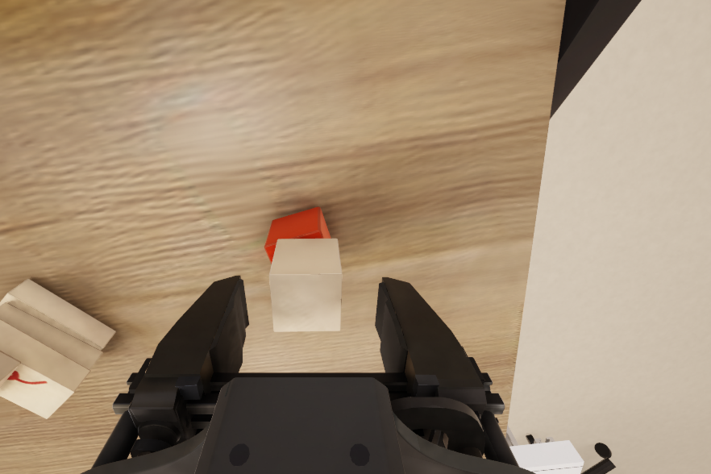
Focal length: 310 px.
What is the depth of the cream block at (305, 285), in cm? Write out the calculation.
Actual size ≈ 4.1 cm
Edge pixels: (305, 238), (305, 331)
Apparent size = 331 − 238 = 93 px
Depth = focal length × actual size / apparent size = 310 × 4.1 / 93 = 13.7 cm
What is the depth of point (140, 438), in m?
0.077
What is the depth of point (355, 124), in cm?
15.8
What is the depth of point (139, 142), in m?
0.160
